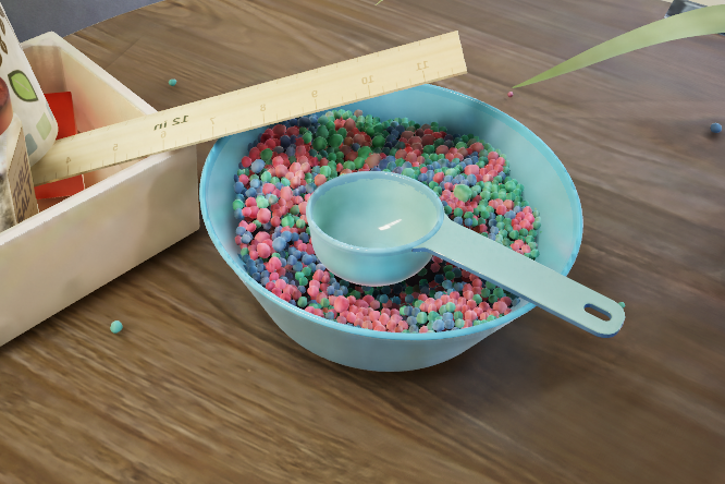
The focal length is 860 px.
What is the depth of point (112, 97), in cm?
45.4
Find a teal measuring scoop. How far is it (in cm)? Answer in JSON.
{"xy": [363, 225], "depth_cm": 41.8}
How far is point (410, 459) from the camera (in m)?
0.371
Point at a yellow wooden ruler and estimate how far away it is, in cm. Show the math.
Position in the image: (413, 64)
Edges: (35, 164), (462, 51)
Apparent size = sqrt((462 - 35)^2 + (164 - 51)^2) = 442 px
Actual size ≈ 21.5 cm
Distance from the camera = focal length * actual size / apparent size = 860 * 21.5 / 442 = 41.8 cm
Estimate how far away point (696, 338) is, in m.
0.427
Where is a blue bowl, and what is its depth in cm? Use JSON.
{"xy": [381, 351], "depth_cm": 35.6}
